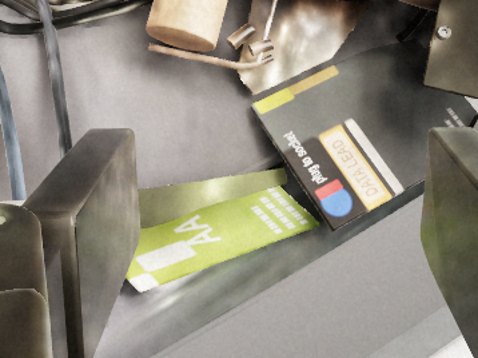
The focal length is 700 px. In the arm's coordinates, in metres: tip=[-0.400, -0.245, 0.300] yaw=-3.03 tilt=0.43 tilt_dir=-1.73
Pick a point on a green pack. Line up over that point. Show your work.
Green pack: pixel (257, 215)
Spot straight below the gripper: (213, 201)
Error right in the picture: about 0.021 m
Error up in the picture: about -0.006 m
Picture right, in the arm's axes = (cos(yaw), sin(yaw)) = (cos(-3.03), sin(-3.03)) = (-0.994, -0.111)
Picture up, in the arm's axes = (-sin(yaw), cos(yaw)) = (0.111, -0.994)
Move = error right * picture right + error up * picture up = 0.021 * (-0.994, -0.111) + (-0.006) * (0.111, -0.994) = (-0.022, 0.004) m
Goal = tip + move = (-0.400, -0.245) + (-0.022, 0.004) = (-0.422, -0.241) m
Distance to move = sqrt((-0.022)^2 + 0.004^2) = 0.022 m
Lined up before the move (within 0.02 m)? 0.022 >= 0.02, so no
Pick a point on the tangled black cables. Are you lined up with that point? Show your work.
Tangled black cables: pixel (86, 3)
Spot straight below the gripper: (213, 201)
Error right in the picture: about -0.063 m
Error up in the picture: about 0.095 m
Picture right, in the arm's axes = (cos(yaw), sin(yaw)) = (cos(-3.03), sin(-3.03)) = (-0.994, -0.111)
Picture up, in the arm's axes = (-sin(yaw), cos(yaw)) = (0.111, -0.994)
Move = error right * picture right + error up * picture up = -0.063 * (-0.994, -0.111) + 0.095 * (0.111, -0.994) = (0.073, -0.087) m
Goal = tip + move = (-0.400, -0.245) + (0.073, -0.087) = (-0.327, -0.332) m
Distance to move = sqrt(0.073^2 + (-0.087)^2) = 0.114 m
Lined up (within 0.02 m)? 0.114 >= 0.02, so no
